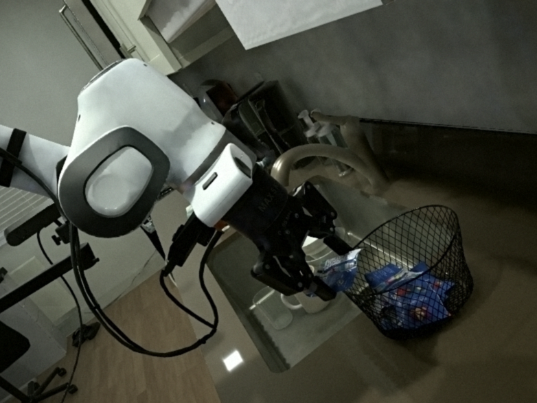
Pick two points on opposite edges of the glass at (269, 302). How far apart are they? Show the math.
Actual size ≈ 11.5 cm
Opposite edges: (260, 291), (288, 324)
Size in the image = sqrt((288 - 260)^2 + (324 - 291)^2) = 43 px
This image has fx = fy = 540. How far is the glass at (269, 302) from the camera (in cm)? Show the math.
Depth = focal length * actual size / size in the image = 540 * 11.5 / 43 = 144.4 cm
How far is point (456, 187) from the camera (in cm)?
105.4
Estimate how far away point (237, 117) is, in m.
1.715
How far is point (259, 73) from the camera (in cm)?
195.6
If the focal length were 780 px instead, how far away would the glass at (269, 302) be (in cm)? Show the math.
Depth = focal length * actual size / size in the image = 780 * 11.5 / 43 = 208.6 cm
